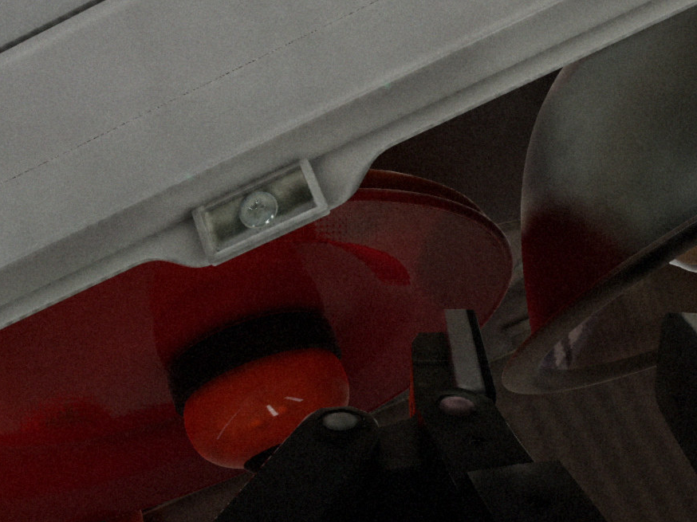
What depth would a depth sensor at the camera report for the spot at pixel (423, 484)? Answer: 11.7 centimeters
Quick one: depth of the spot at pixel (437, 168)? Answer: 25.5 centimeters
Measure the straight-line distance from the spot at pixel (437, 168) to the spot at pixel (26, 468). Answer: 20.5 centimeters
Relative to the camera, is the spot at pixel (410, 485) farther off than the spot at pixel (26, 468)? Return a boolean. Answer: false
